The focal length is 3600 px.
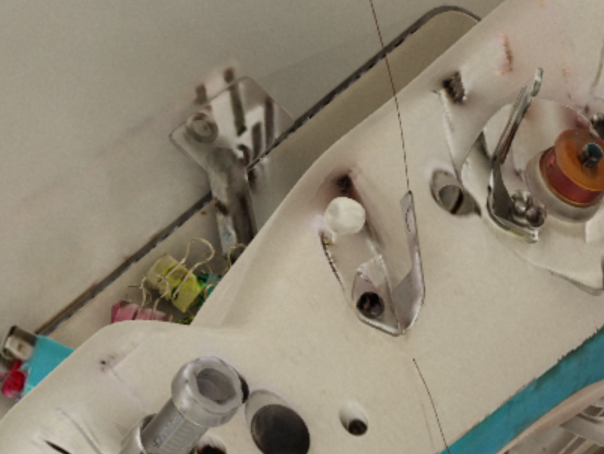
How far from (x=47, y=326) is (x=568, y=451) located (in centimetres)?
17.5

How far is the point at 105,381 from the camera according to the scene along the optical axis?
0.887 m

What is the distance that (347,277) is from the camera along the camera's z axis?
0.940 m

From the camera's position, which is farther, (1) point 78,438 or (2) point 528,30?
(2) point 528,30

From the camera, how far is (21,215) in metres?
1.199

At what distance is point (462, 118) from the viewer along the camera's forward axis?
0.997 m

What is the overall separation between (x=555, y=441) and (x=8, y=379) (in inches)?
7.15

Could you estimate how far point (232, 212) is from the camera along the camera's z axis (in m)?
1.228

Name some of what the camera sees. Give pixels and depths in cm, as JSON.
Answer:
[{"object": "yellow binder clip", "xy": [179, 287], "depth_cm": 119.9}, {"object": "rose binder clip", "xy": [144, 313], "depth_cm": 118.4}, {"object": "metal bracket", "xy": [227, 206], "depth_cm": 122.8}]

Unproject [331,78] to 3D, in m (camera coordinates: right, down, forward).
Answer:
(0.011, -0.053, 1.302)

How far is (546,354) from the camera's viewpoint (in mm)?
961

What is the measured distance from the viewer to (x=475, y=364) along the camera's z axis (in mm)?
944

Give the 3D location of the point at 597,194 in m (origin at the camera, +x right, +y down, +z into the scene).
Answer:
(0.081, -0.009, 0.982)

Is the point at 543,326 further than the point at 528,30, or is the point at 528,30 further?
the point at 528,30

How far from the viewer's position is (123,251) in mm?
1211

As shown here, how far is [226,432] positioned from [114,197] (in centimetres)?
34.1

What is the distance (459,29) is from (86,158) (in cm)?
18.4
